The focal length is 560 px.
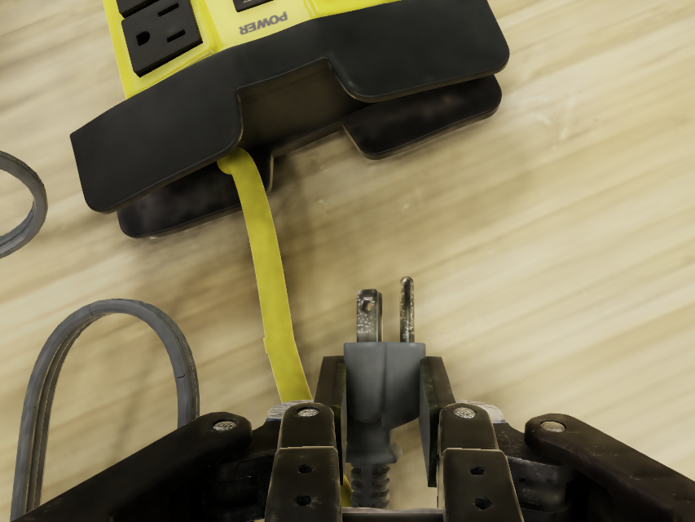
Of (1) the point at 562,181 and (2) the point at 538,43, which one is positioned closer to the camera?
(1) the point at 562,181

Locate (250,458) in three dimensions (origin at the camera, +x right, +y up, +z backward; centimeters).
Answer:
(-2.1, -4.3, -12.1)

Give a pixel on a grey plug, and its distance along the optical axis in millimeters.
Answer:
(384, 387), 162 millimeters

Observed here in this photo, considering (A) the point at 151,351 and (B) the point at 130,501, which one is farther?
(A) the point at 151,351

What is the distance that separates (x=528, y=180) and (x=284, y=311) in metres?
0.11

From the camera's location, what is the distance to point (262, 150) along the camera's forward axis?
0.752 ft

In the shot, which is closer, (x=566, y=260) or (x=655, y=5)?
(x=566, y=260)

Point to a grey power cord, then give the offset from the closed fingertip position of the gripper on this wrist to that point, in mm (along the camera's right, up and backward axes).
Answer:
[186,382], offset (-54, 6, 24)

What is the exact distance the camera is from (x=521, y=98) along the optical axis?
0.752 ft

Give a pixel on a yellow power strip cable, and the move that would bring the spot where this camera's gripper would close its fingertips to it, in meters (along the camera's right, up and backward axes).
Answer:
(269,274), offset (-0.038, 0.034, -0.019)

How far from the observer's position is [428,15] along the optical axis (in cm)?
19.7

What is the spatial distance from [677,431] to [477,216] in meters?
0.10

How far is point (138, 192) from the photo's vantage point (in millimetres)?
193

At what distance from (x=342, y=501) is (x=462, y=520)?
0.09 m

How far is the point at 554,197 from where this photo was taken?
0.21 m

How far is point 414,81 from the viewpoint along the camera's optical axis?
0.621 ft

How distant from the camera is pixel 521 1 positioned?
0.24 m

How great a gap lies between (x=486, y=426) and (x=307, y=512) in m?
0.05

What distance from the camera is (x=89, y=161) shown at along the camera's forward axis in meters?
0.20

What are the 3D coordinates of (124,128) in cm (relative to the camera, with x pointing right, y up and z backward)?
(-7.8, 4.6, -19.9)
